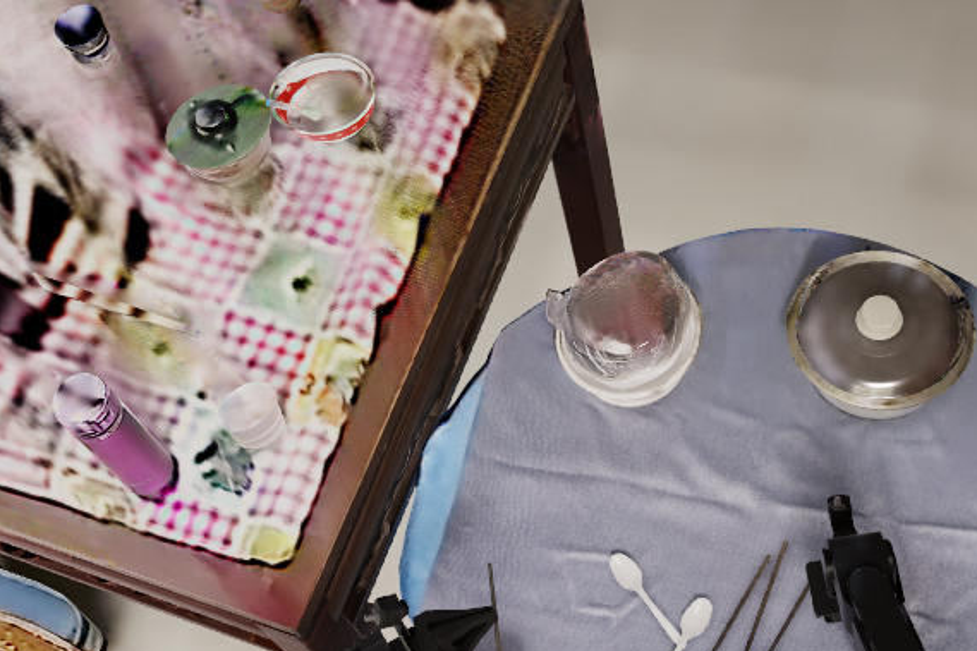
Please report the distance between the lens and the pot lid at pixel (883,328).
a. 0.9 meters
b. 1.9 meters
b. 1.9 meters

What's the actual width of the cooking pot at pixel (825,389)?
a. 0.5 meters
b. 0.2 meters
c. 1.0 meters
b. 0.2 meters

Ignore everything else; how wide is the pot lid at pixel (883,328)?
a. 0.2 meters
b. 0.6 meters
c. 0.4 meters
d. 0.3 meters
a. 0.2 meters

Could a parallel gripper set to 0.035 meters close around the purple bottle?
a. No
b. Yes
a. No

